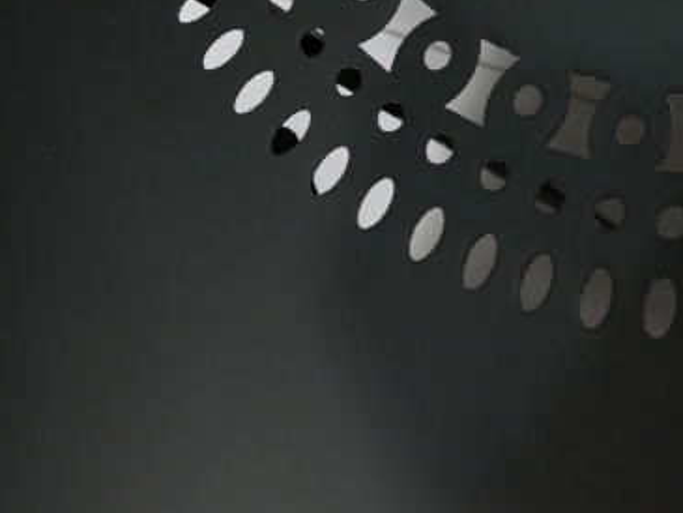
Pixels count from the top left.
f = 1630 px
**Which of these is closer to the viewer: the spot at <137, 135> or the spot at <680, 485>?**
the spot at <680, 485>

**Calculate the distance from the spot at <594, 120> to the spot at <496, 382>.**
roughly 4.4 cm

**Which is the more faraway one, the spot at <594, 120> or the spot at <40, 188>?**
the spot at <40, 188>

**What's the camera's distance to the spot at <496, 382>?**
roughly 25.7 cm

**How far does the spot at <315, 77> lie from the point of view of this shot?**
roughly 28.2 cm

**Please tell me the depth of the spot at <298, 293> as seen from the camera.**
roughly 27.6 cm

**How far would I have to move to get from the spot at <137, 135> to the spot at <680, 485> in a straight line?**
roughly 11.7 cm

